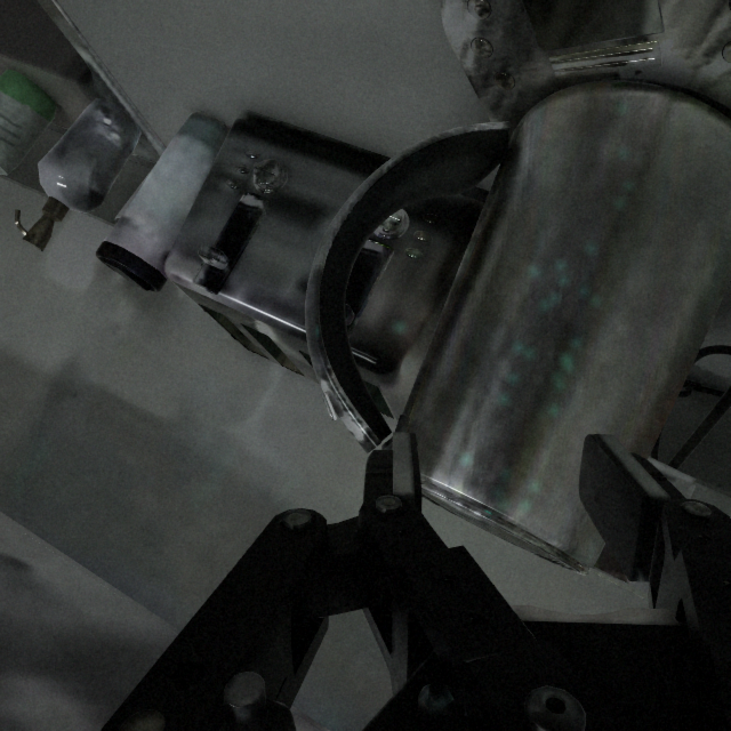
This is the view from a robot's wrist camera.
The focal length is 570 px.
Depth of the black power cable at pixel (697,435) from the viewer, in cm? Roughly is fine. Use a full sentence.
Measured from the camera, the black power cable at pixel (697,435) is 44 centimeters away.
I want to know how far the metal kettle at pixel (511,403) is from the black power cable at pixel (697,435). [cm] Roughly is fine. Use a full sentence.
From the metal kettle at pixel (511,403) to the black power cable at pixel (697,435) it is 27 centimeters.
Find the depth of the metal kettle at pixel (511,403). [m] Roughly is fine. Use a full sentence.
The distance from the camera to the metal kettle at pixel (511,403) is 0.25 meters.
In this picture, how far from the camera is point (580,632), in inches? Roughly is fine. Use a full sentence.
The z-distance from the camera to point (580,632) is 3 inches.
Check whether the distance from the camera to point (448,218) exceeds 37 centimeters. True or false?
True
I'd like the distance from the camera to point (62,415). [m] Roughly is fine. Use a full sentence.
The depth of point (62,415) is 0.74 meters.
